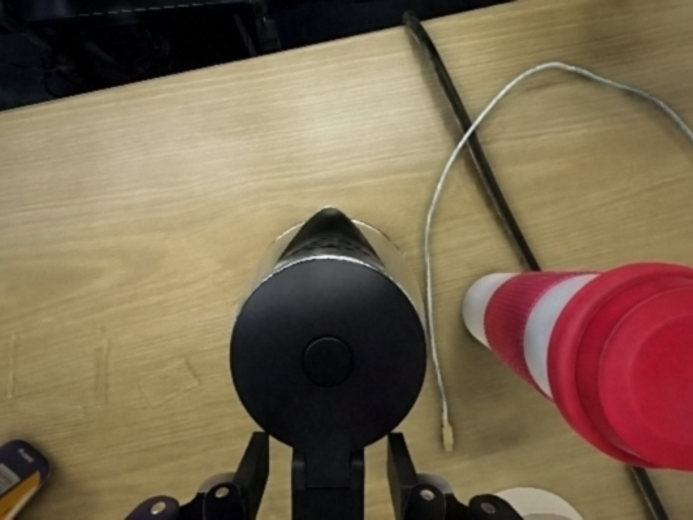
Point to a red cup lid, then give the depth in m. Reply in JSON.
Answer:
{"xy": [685, 394], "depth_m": 0.149}

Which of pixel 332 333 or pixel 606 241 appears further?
pixel 606 241

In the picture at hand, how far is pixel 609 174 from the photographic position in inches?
12.72

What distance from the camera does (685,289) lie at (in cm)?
14.4

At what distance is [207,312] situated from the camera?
0.314m

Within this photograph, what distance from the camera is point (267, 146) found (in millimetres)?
313

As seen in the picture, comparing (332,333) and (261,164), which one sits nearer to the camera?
(332,333)

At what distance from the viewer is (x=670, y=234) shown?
1.070 feet

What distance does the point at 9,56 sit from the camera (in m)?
1.087

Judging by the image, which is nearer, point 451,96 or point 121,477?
point 451,96

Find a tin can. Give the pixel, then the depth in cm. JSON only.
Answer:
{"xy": [1, 498], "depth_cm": 26.5}

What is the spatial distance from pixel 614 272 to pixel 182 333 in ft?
1.070

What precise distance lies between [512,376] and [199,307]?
304mm

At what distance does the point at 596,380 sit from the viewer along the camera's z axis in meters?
0.146

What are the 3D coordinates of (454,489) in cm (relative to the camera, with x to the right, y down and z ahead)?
(10.2, 22.0, 32.6)

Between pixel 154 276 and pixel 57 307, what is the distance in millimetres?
96

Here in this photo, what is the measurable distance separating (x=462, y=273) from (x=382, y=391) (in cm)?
21.7

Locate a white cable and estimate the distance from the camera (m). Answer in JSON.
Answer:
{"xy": [447, 432], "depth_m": 0.318}

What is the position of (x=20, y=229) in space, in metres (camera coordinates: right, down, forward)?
(-0.308, -0.029, 0.307)

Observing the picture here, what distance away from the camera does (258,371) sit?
128mm
